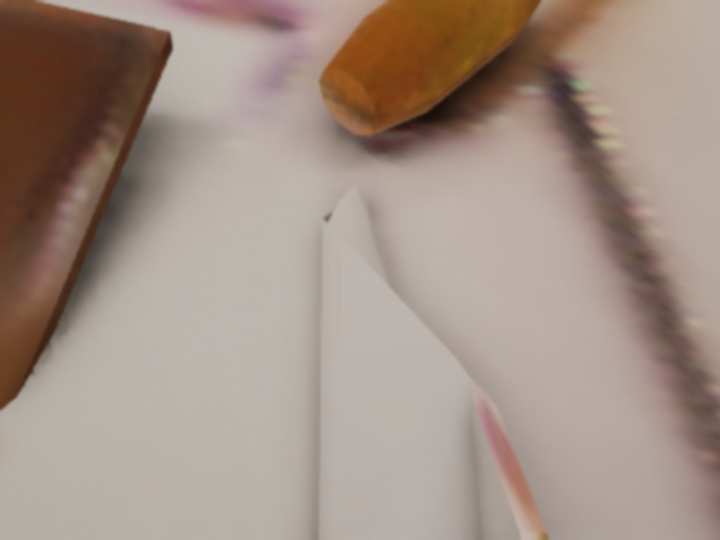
Q1. In this picture, how far from the camera is the white flat panel @ <409, 400>?
A1. roughly 11.3 inches

Q2. Report the depth value at point <332, 389>.
A2. roughly 11.6 inches

Q3. From this vantage point, how far off is point <409, 329>?
A3. roughly 11.8 inches

Q4. How far away does point <465, 51> sit from the point where this was shot?
A4. roughly 13.8 inches

Q5. farther from camera: point <327, 293> or point <355, 535>?
A5. point <327, 293>

